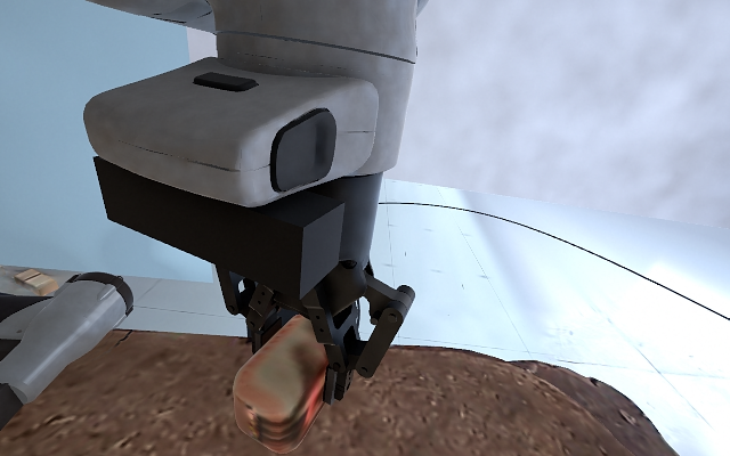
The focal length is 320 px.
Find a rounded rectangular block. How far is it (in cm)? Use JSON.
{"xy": [289, 400], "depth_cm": 18.6}
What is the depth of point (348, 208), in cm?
14.6
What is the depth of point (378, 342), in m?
0.179
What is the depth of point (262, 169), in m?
0.085
